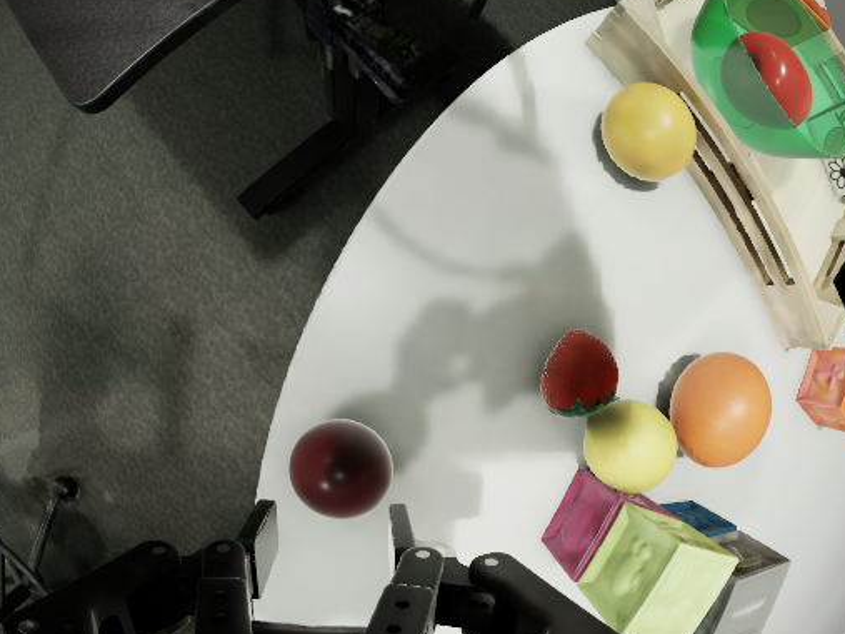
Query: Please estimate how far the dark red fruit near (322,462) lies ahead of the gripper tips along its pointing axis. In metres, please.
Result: 0.037 m
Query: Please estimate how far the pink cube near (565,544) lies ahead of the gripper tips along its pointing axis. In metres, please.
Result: 0.061 m
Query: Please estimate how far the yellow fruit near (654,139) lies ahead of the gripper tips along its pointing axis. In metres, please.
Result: 0.038 m
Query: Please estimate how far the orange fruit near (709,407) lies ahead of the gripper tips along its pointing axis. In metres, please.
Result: 0.032 m
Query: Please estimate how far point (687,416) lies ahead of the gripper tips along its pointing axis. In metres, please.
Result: 0.045 m
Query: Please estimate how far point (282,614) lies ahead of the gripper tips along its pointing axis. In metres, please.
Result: 0.087 m
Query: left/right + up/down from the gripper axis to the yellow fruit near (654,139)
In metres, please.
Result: right by 0.172 m, up by 0.177 m
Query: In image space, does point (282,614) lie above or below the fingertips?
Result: below
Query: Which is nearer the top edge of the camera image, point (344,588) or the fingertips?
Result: the fingertips
